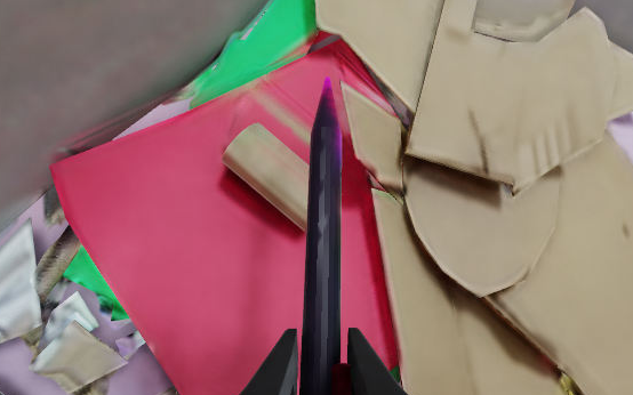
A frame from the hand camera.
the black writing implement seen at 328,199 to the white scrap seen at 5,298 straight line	7 inches
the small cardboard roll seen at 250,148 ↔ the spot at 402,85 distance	5 inches
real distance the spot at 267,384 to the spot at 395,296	7 inches
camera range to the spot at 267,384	3 inches
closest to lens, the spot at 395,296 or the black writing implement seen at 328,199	the black writing implement seen at 328,199
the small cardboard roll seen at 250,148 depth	8 inches
